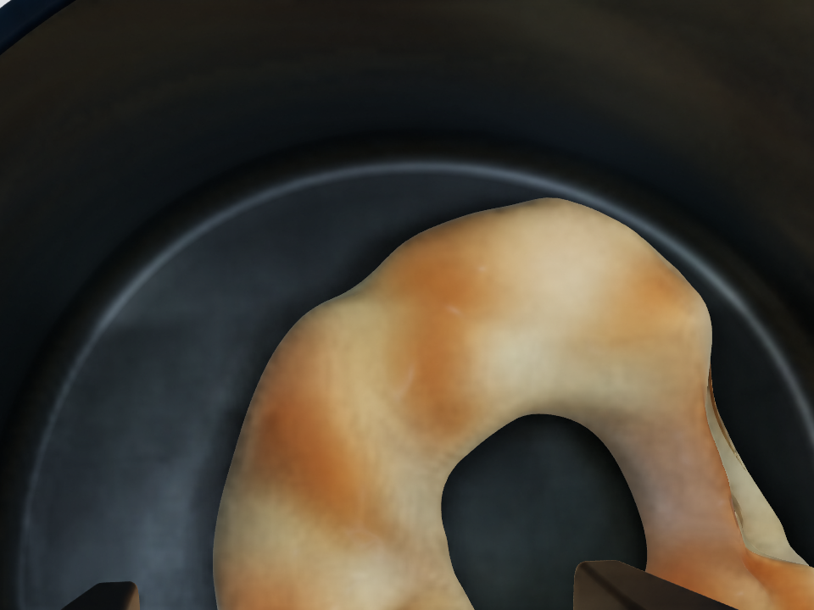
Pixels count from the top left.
Before grasping the donut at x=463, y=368, what lateral and vertical alignment move is needed in cm?
right: 2 centimeters / up: 1 centimeter
Looking through the gripper camera, what's the vertical distance between the gripper's aim line and the surface at x=225, y=138 in cm?
up: 5 centimeters
Is the target, the surface at x=732, y=157, left or right of where the fingers are?
right
In the gripper frame, how far must I translate up or down so I'm aligned with the surface at x=732, y=157 in cm?
up: 4 centimeters
Should the end effector go left or right so it's aligned with the surface at x=225, y=138?
left
